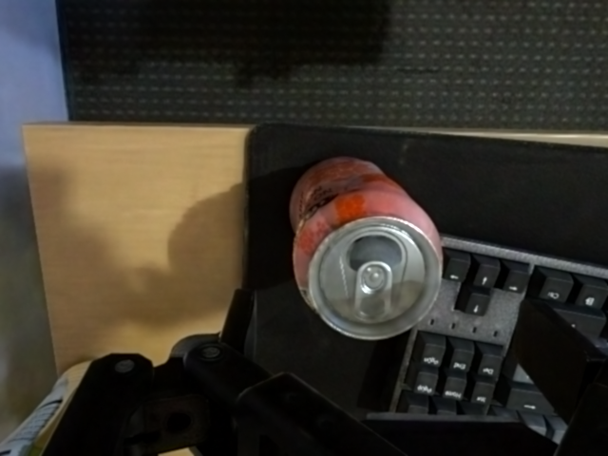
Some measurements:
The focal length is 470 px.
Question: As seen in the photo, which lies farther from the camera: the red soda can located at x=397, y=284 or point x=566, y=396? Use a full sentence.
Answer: From the camera's viewpoint, the farther of the red soda can located at x=397, y=284 and point x=566, y=396 is the red soda can located at x=397, y=284.

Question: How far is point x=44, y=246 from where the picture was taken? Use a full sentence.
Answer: From the look of it, point x=44, y=246 is 31.9 cm from the camera.

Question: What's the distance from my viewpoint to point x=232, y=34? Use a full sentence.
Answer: Relative to the camera, point x=232, y=34 sits at a depth of 100.2 cm.

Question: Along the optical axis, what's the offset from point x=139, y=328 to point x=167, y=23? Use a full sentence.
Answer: With point x=139, y=328 set to zero depth, point x=167, y=23 sits at 65.8 cm.

